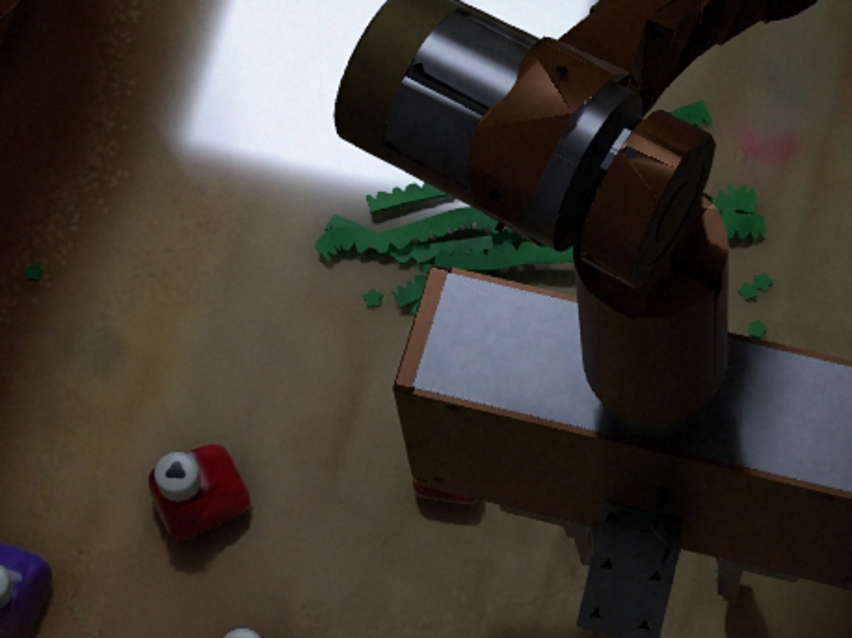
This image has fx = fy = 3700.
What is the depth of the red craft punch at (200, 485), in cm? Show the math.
True size ≈ 3.2 cm
Opposite edges: (156, 508), (237, 467)
Size in pixels = √((237 − 156)² + (508 − 467)²) = 91 px
Distance from the camera = focal length × true size / size in pixels = 3700 × 3.2 / 91 = 130.1 cm
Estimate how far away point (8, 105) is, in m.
1.373
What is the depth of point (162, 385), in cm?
132.5
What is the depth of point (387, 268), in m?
1.338
